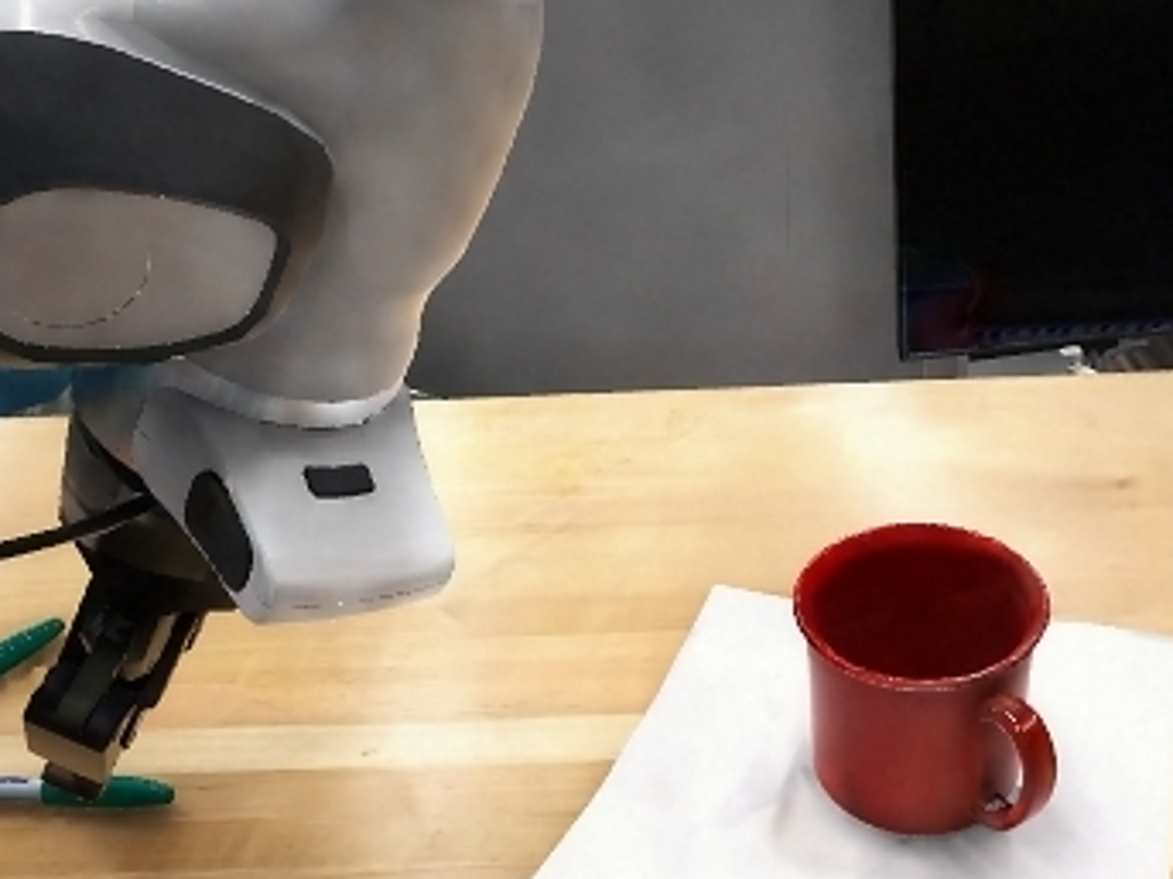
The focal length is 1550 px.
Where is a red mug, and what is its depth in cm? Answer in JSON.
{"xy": [884, 747], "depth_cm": 53.5}
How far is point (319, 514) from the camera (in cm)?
42.7
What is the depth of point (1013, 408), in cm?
78.6
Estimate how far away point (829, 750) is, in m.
0.560
